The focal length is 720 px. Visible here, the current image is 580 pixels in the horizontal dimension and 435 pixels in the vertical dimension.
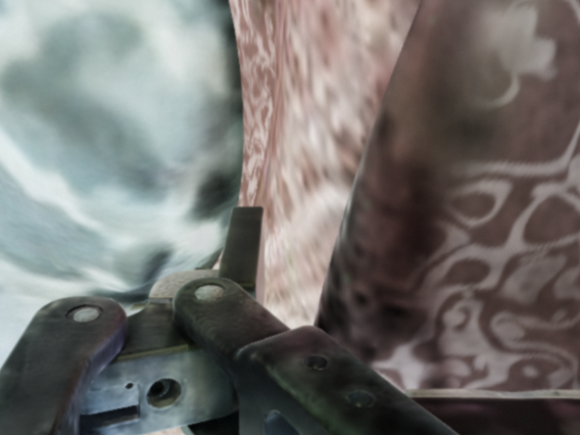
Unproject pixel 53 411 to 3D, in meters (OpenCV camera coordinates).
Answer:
(-0.029, 0.024, 0.091)

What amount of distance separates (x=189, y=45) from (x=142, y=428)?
0.173 m

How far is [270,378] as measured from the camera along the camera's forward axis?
0.302 feet

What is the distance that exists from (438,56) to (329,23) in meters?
0.083

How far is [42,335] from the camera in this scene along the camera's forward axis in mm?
106

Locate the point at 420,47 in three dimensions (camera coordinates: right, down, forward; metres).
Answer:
(0.015, -0.019, 0.082)

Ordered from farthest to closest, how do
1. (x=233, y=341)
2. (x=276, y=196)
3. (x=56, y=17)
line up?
(x=56, y=17) → (x=276, y=196) → (x=233, y=341)

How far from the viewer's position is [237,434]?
120mm

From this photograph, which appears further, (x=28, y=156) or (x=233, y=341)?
(x=28, y=156)

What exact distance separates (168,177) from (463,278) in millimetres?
199

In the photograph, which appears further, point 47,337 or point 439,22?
point 47,337

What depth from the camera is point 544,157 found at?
8.6cm

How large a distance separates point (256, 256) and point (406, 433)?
0.201ft

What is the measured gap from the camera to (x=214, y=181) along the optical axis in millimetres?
299

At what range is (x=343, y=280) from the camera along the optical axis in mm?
106

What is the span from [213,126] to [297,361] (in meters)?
0.198

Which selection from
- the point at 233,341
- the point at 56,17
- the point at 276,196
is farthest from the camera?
the point at 56,17

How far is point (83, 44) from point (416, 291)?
20.0 centimetres

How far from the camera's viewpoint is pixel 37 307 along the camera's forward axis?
35.8cm

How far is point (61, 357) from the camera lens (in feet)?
0.332

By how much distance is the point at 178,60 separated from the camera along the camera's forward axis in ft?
0.857

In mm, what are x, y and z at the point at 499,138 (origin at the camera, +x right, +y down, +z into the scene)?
(25, -9, 84)
